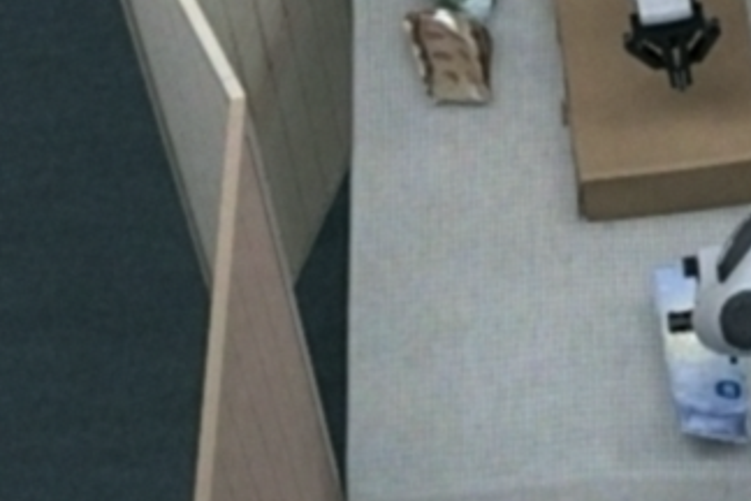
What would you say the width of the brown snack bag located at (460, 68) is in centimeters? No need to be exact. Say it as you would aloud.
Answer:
Ten centimetres.
